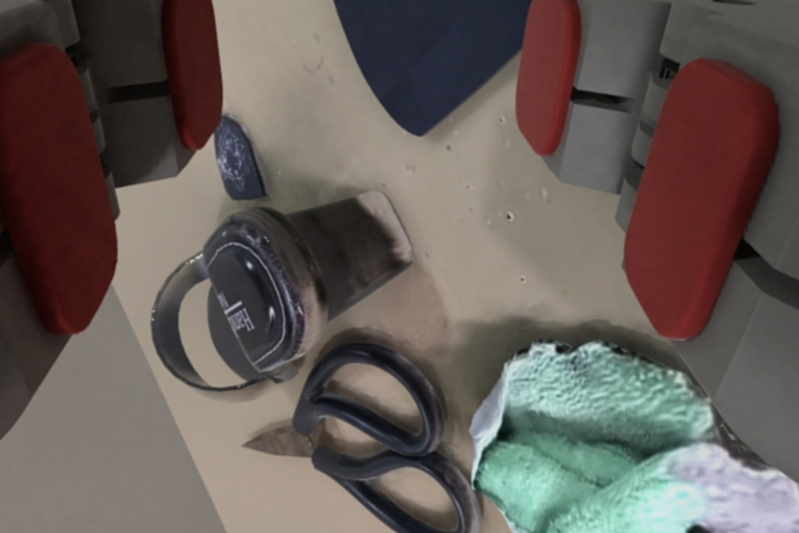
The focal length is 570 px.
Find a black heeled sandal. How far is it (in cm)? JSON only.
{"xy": [301, 262], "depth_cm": 18.6}
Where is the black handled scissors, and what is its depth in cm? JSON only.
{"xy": [296, 439], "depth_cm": 34.8}
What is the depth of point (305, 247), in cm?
19.0
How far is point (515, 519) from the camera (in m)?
0.192
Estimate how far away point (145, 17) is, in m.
0.095
